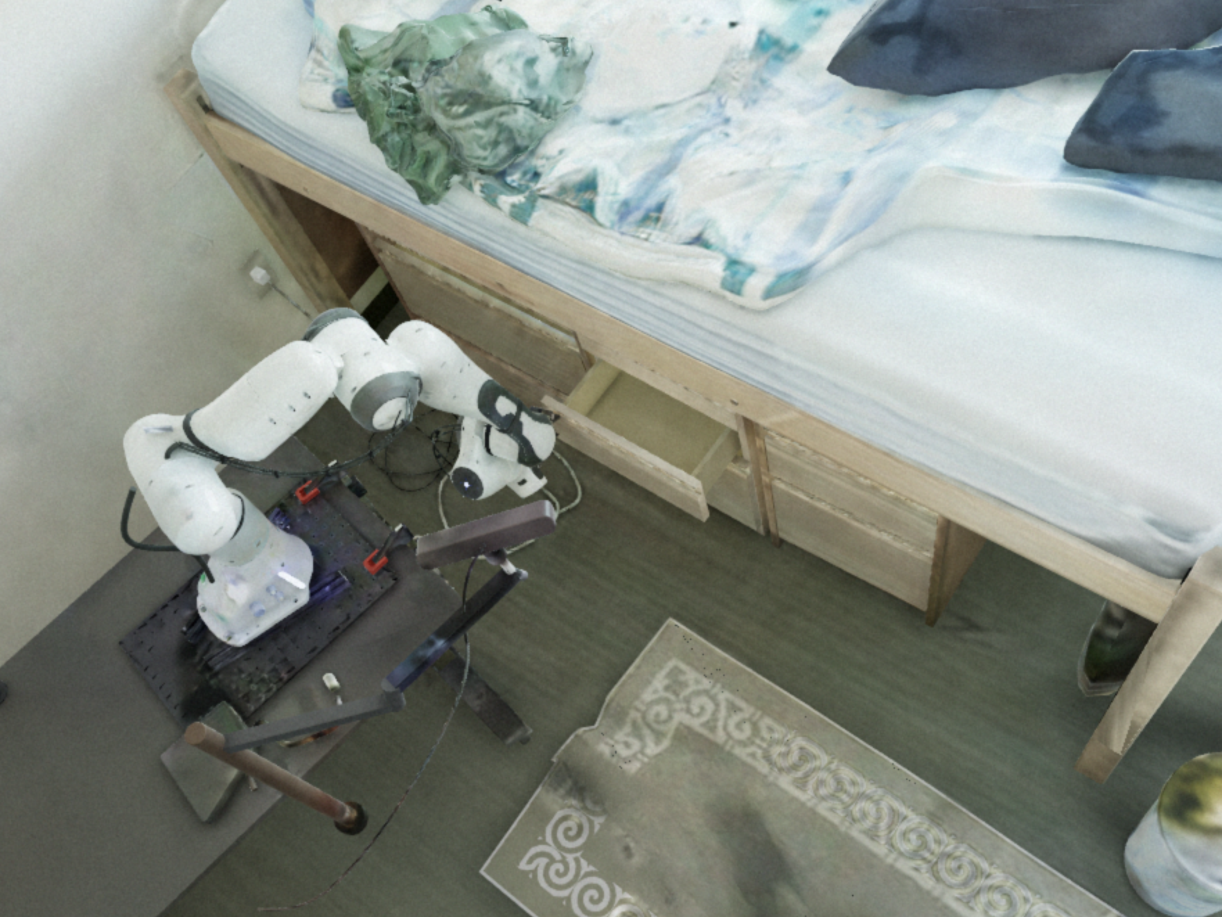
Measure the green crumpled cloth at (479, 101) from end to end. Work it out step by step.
Actual size ≈ 40.4 cm
Opposite edges: (360, 118), (585, 87)
Apparent size = √((585 - 360)² + (118 - 87)²) = 227 px
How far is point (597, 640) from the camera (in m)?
2.767
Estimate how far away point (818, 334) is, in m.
1.749
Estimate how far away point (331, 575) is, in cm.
210.3
